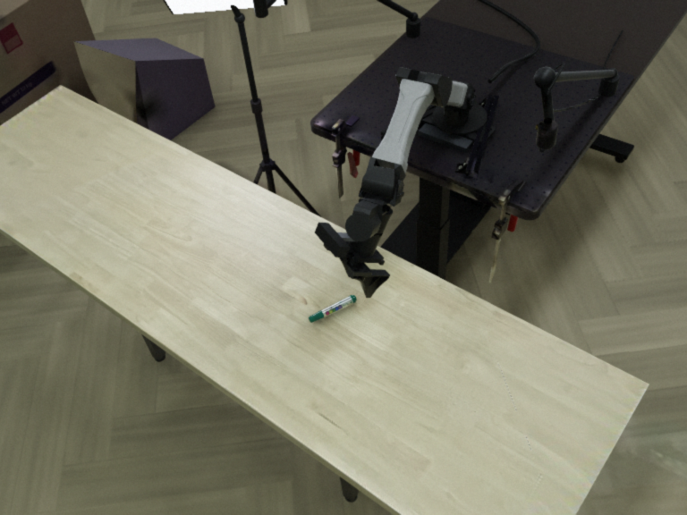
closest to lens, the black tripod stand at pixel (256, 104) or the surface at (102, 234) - the surface at (102, 234)
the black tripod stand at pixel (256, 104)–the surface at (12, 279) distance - 1.26 metres
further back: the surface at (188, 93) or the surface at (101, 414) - the surface at (188, 93)
